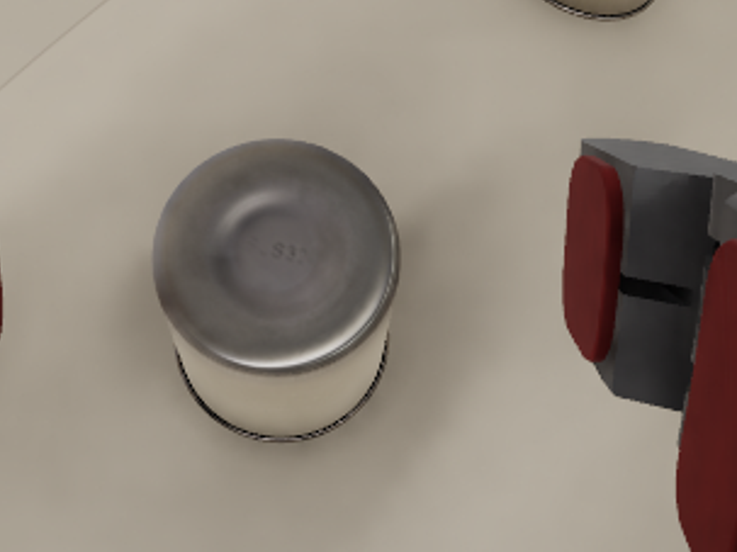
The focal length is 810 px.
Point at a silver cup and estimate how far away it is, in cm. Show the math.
Position in the image: (290, 224)
Edge pixels: (155, 290), (396, 290)
Size in pixels = 396 - 155 = 241 px
Physical size ≈ 4.4 cm
Distance from the camera = focal length * physical size / size in pixels = 810 * 4.4 / 241 = 14.8 cm
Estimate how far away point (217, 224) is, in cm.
14.8
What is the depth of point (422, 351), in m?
0.228
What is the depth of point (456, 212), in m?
0.236
